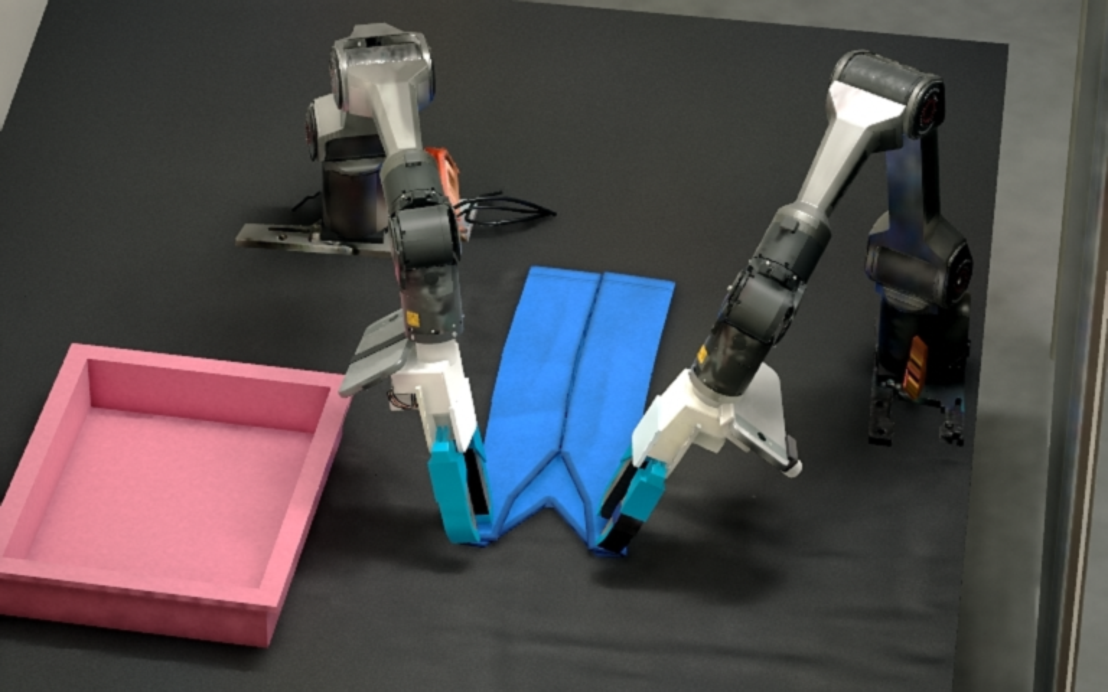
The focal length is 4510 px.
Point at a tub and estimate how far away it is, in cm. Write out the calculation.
Position in the image: (195, 545)
Edges: (14, 474), (315, 512)
Size in pixels = sqrt((315 - 14)^2 + (512 - 474)^2) = 303 px
True size ≈ 30.2 cm
Distance = focal length * true size / size in pixels = 4510 * 30.2 / 303 = 449.5 cm
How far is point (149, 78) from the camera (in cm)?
507.6
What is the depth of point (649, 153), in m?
4.96
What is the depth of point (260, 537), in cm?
444.1
